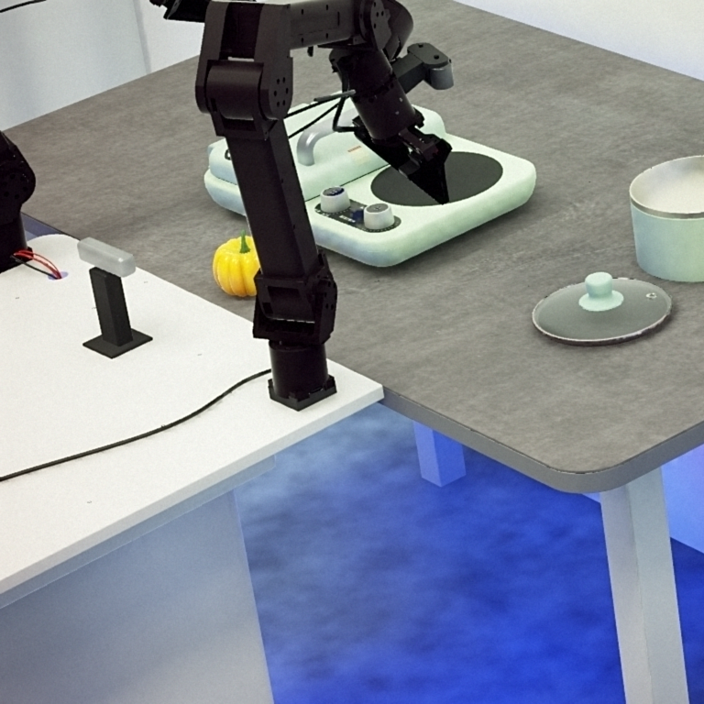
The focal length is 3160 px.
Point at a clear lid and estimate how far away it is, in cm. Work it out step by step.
Position in the image: (577, 308)
Edge pixels: (532, 323), (670, 295)
Span in the image = sqrt((670 - 532)^2 + (323 - 295)^2) = 141 px
Actual span ≈ 15.8 cm
Distance = focal length * actual span / span in the image = 3160 * 15.8 / 141 = 354.1 cm
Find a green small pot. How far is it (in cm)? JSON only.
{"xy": [689, 233], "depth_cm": 353.5}
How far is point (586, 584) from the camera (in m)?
4.489
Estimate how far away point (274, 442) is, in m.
3.355
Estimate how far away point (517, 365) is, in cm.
343.7
